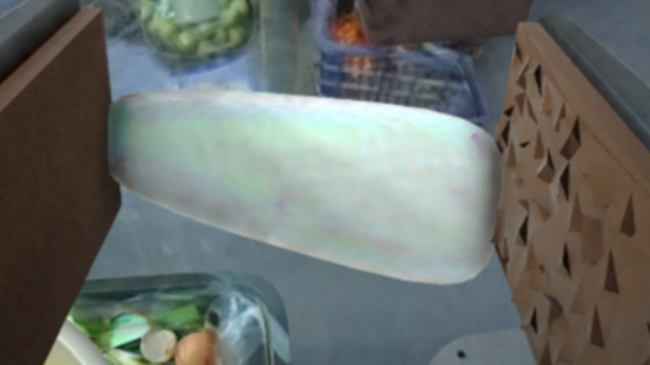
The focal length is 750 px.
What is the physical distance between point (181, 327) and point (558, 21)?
2.761 ft

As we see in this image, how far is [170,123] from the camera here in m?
0.083

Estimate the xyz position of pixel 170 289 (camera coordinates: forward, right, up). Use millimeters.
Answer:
(854, -174, -121)

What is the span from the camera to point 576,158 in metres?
0.061

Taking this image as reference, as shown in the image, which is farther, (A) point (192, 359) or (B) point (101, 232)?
(A) point (192, 359)

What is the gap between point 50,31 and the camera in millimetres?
73

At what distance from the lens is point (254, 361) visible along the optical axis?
2.628ft

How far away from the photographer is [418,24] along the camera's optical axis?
169.3 cm

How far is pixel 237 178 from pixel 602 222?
41mm

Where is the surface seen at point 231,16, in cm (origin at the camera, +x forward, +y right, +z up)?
(161.3, -19.9, 35.4)

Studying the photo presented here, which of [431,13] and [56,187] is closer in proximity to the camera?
[56,187]

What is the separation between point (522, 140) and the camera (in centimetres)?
7.5

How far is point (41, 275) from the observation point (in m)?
0.065

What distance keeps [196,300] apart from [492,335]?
1.190ft

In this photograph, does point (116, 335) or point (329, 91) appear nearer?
point (116, 335)

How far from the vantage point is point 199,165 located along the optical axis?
0.083m
